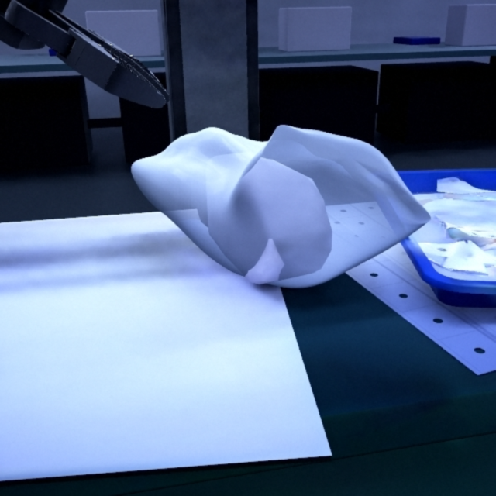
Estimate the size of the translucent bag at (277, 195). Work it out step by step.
Actual size ≈ 19.0 cm
Edges: (193, 242), (371, 145)
Size in the image = sqrt((371 - 193)^2 + (242 - 145)^2) = 203 px
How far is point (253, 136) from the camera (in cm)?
94.8
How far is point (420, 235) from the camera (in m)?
0.602
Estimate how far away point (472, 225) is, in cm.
61.7
